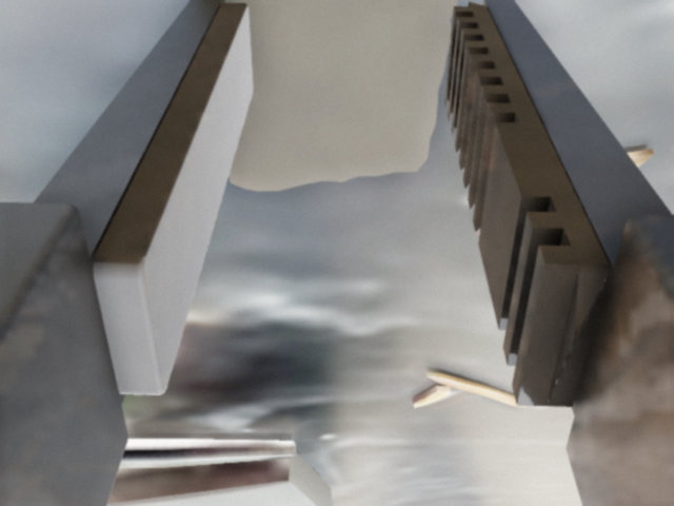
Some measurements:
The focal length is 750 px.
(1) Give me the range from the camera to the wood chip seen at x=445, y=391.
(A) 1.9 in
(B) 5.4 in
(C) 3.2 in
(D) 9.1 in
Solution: D
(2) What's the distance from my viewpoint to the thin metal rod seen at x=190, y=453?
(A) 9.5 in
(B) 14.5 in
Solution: A
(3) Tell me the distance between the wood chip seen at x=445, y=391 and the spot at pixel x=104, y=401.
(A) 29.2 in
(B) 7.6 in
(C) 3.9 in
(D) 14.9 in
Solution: B
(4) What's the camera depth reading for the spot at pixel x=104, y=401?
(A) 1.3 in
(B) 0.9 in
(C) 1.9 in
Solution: C
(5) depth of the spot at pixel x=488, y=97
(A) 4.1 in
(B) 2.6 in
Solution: B
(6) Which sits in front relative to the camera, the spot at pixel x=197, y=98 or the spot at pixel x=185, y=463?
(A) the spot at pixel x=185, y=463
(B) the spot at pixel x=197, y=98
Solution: B
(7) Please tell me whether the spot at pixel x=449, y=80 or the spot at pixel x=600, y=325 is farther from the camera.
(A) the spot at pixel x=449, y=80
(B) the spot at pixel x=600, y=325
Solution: A
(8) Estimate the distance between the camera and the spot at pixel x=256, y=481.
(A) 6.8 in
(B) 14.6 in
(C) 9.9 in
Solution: C
